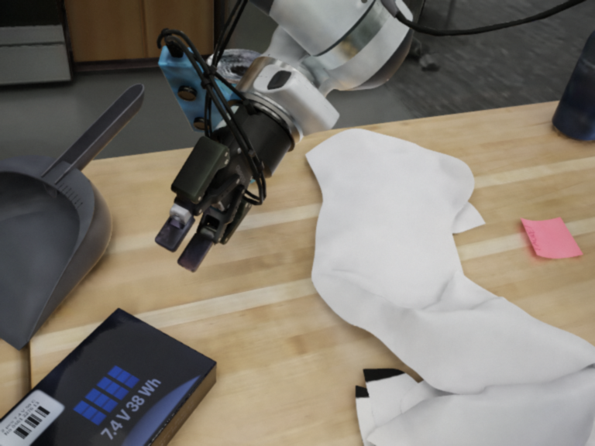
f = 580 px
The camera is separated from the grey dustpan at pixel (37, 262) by 70.1 centimetres.
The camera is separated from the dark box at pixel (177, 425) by 55.5 centimetres.
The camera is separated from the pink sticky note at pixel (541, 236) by 83.0 centimetres.
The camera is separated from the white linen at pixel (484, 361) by 59.4 centimetres.
